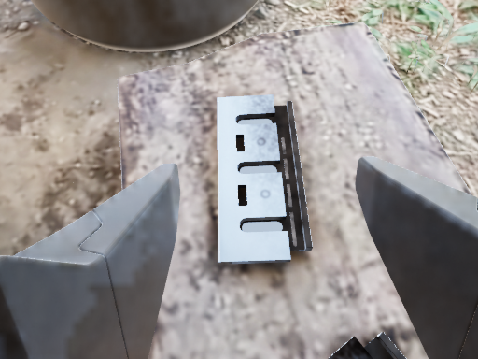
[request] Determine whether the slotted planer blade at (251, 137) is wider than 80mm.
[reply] No
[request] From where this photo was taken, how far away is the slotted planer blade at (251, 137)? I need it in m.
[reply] It's about 0.176m away.
